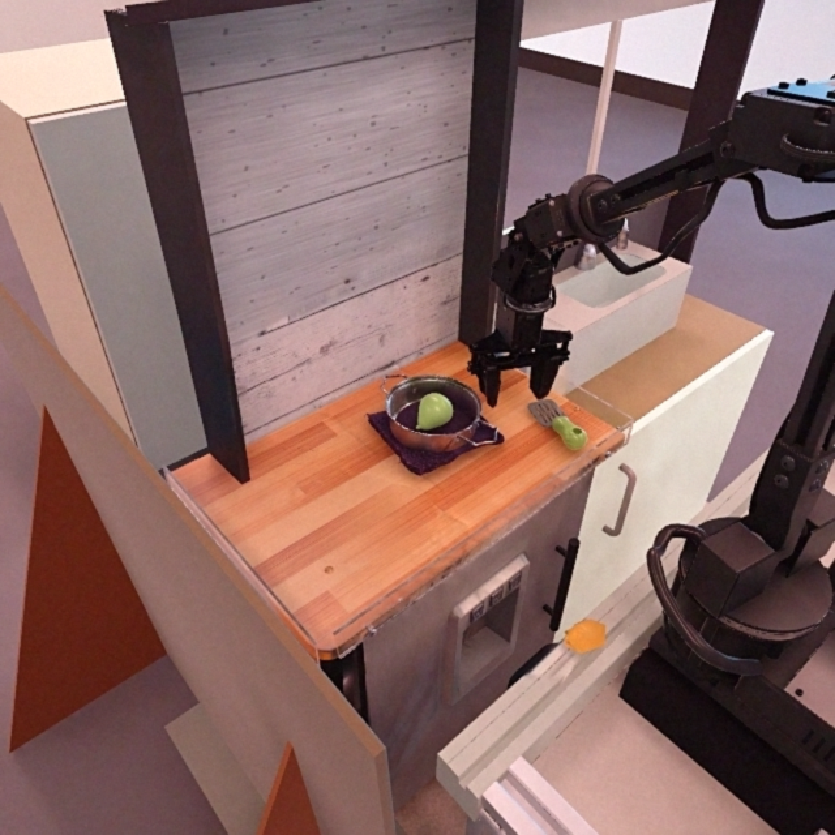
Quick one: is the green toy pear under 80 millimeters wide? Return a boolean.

true

